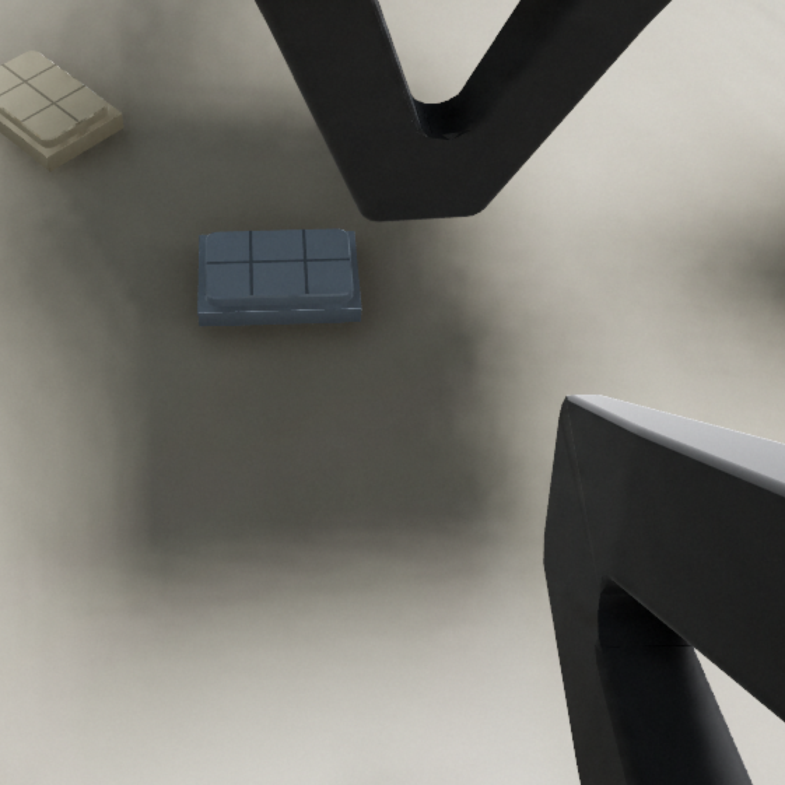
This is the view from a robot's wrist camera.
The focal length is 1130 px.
> fingertips to the small beige-grey plate seen at (13,90), full move in tool frame pls
Report lengths in millimetres. Digits only. Use signs: + is right and down and forward.
[-44, 0, 122]
> How far is the spot at pixel (546,105) from the fingertips, broken down into sideways, up-down and forward-back (millimetres)? Digits only. Count right and down and forward as positive.
[29, -16, 46]
> Compute the lateral displacement of the blue-grey plate seen at (237,270) from the center of the fingertips. Report lengths in millimetres. Digits only. Positive means right.
-5
> How far ahead of the fingertips, along the approach axis, is the blue-grey plate seen at (237,270) (millimetres)? Digits only.
85
> Which side would I find the spot at pixel (66,108) on relative to my fingers, left or right?
left
> Before approaching the spot at pixel (372,102), how far must I move horizontally and vertically to be lined up (millimetres)? Digits only. Use signs: + is right and down.
[11, -17]
> what's the forward distance to the spot at pixel (372,102) from the fingertips along the approach axis
Report lengths in millimetres. Digits only.
43
> Depth of the spot at pixel (66,108) from the viewer (millimetres)? Digits only.
188
